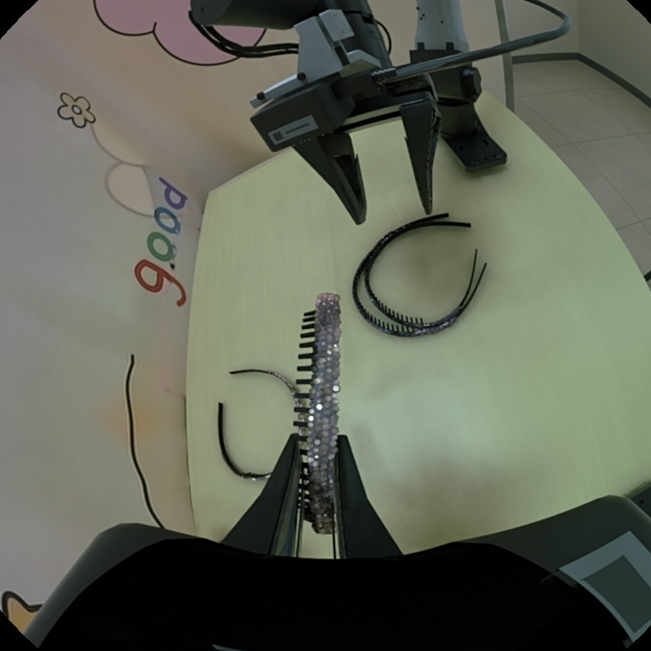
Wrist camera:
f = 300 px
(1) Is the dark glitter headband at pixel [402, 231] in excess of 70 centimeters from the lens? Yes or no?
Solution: No
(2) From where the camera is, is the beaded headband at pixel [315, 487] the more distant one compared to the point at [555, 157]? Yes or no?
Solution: No
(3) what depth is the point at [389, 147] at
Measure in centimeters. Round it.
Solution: 44 centimeters
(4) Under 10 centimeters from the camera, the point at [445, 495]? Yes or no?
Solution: No
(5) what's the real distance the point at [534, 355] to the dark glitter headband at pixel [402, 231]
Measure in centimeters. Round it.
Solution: 21 centimeters
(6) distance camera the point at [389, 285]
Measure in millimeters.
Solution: 345 millimeters
